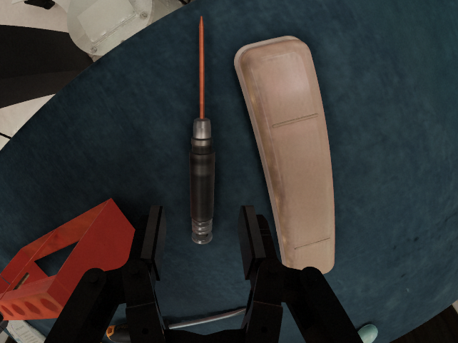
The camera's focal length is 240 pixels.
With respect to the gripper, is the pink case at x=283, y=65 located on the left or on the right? right
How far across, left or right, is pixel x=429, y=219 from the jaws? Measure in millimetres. right 251 mm
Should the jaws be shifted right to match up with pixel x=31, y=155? no
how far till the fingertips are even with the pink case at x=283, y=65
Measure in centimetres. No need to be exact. ~4 cm
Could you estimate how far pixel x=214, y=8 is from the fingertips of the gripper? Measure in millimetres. ~134 mm
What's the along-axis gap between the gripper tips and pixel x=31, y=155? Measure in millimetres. ~65 mm
